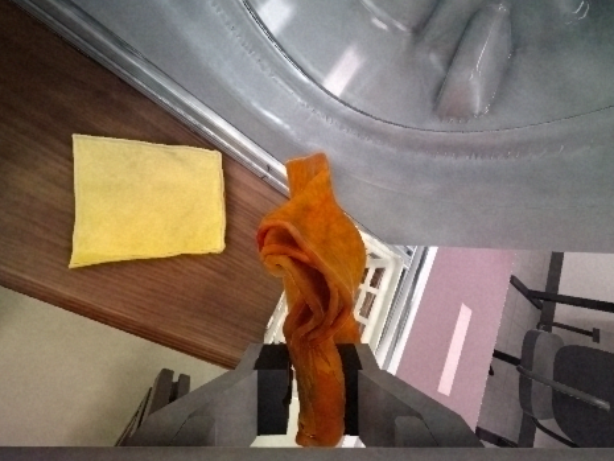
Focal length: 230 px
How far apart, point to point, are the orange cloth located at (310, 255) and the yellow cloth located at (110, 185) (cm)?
20.1 centimetres.
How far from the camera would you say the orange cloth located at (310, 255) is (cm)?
5.6 centimetres.
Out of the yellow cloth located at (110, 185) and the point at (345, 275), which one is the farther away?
The yellow cloth located at (110, 185).
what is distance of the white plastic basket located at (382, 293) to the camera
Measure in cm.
23.0 centimetres.
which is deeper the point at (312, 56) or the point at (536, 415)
The point at (536, 415).
